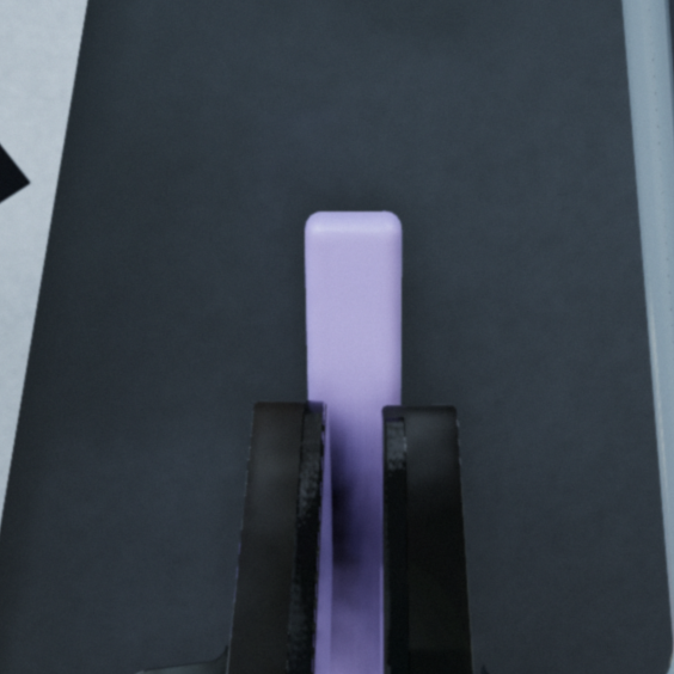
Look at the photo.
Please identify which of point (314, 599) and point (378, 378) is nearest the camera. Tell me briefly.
Closer: point (314, 599)

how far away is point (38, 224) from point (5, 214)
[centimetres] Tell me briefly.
Estimated: 0.3 cm.

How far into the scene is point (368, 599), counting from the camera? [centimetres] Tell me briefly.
Its depth is about 14.2 cm.

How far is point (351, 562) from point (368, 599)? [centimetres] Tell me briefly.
Roughly 0.5 cm.

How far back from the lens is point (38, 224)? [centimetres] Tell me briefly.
Close to 12.1 cm.

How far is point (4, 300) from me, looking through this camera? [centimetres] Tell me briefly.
Point (4, 300) sits about 12.4 cm away.

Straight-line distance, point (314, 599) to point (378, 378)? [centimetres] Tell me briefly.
Looks like 2.7 cm.

